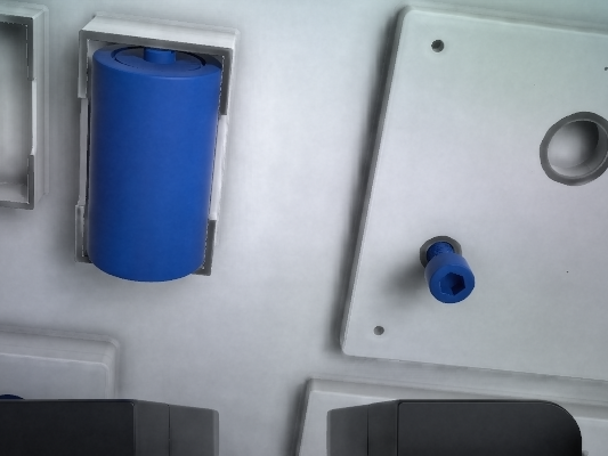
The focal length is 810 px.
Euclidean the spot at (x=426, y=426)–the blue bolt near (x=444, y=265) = 10.3 cm.
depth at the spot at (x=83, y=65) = 20.5 cm.
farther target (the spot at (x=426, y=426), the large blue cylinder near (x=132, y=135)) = The large blue cylinder near (x=132, y=135).
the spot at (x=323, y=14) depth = 22.2 cm.
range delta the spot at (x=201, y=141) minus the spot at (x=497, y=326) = -4.8 cm.
